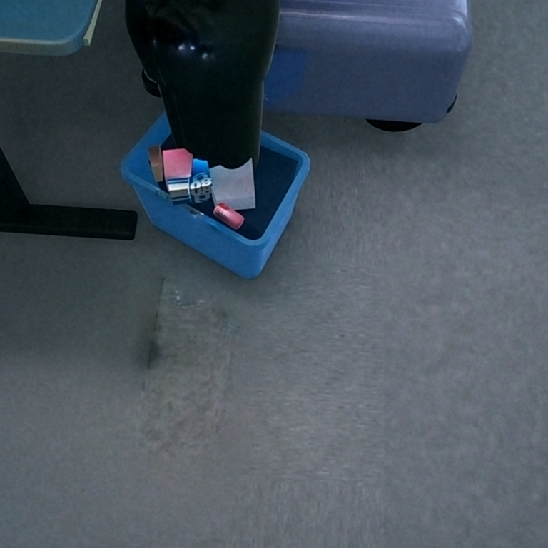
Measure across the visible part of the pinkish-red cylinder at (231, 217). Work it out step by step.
Actual span: about 5.9 cm
Edges: (216, 207), (241, 224)
Span in pixels = sqrt((241 - 216)^2 + (224 - 207)^2) = 30 px
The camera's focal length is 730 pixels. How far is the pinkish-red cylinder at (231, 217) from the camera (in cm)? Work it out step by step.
Distance from the camera = focal length * actual span / span in pixels = 730 * 5.9 / 30 = 143.6 cm
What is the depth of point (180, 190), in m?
1.434
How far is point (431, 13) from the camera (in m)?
1.491
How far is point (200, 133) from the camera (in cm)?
142.8
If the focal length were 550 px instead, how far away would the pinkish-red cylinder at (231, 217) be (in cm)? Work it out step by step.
Distance from the camera = focal length * actual span / span in pixels = 550 * 5.9 / 30 = 108.2 cm
